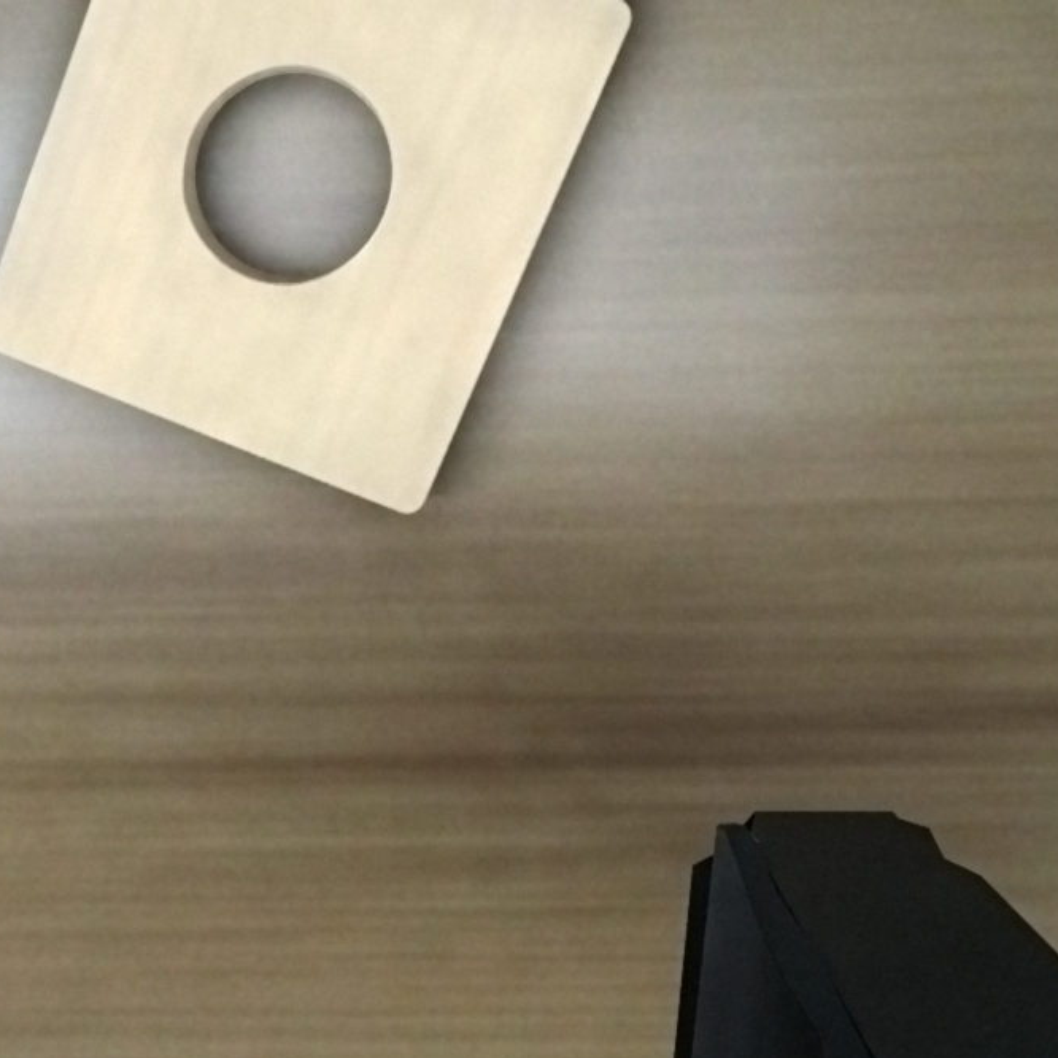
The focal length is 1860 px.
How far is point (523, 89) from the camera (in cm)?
15.7
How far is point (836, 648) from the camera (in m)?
0.17
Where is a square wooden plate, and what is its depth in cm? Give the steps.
Pixel: (451, 83)
Edge pixels: (63, 77), (527, 262)
Size in pixels = √((527 - 63)² + (262 - 77)²) = 500 px
True size ≈ 4.3 cm
Distance from the camera = focal length · true size / size in pixels = 1860 · 4.3 / 500 = 16.0 cm
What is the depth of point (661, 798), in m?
0.18
